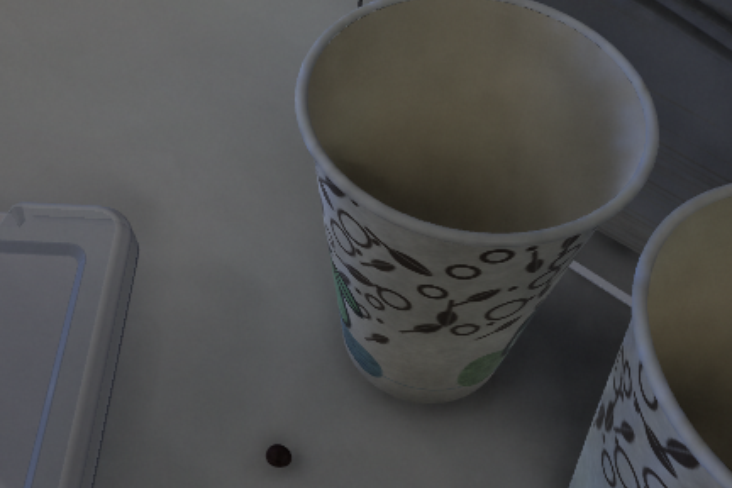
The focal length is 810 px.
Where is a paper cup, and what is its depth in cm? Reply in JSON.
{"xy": [448, 119], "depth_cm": 25.9}
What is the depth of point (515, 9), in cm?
22.8
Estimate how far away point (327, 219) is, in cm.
21.7
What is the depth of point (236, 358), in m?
0.281
